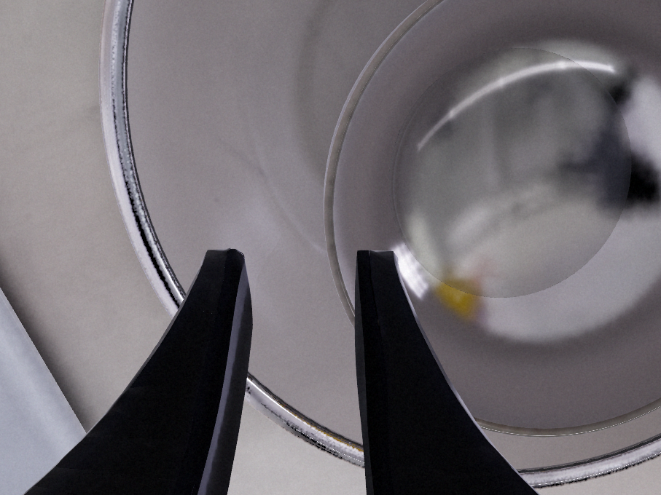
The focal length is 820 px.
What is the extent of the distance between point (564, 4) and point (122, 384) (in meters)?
0.195

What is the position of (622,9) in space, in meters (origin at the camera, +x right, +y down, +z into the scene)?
(0.086, -0.070, 0.242)

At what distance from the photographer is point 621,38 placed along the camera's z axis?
25.1 centimetres

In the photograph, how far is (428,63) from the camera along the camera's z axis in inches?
9.87

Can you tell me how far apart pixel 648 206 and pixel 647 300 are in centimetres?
3.1

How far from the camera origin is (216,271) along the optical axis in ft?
0.453

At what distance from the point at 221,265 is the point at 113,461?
4.4cm

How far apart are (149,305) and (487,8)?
150mm

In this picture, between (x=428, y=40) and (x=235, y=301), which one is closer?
(x=235, y=301)

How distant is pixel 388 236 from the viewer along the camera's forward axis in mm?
264

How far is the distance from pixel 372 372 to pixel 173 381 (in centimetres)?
2.8

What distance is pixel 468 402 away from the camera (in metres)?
0.244

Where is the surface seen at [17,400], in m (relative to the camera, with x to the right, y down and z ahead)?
(-0.109, 0.053, 0.289)

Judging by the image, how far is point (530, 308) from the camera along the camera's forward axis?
277 mm

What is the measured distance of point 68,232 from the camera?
280 millimetres

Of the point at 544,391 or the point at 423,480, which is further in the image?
the point at 544,391

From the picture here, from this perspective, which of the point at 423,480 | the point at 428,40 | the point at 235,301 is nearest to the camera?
the point at 423,480

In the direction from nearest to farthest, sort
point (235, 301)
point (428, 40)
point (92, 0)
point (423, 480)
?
point (423, 480) → point (235, 301) → point (428, 40) → point (92, 0)

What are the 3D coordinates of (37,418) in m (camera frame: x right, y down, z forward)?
(-0.102, 0.060, 0.289)

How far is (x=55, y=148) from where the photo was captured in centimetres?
27.2

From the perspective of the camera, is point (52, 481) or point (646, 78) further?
point (646, 78)

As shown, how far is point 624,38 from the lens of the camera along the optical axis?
25.1 centimetres

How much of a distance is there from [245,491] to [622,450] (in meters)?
0.143
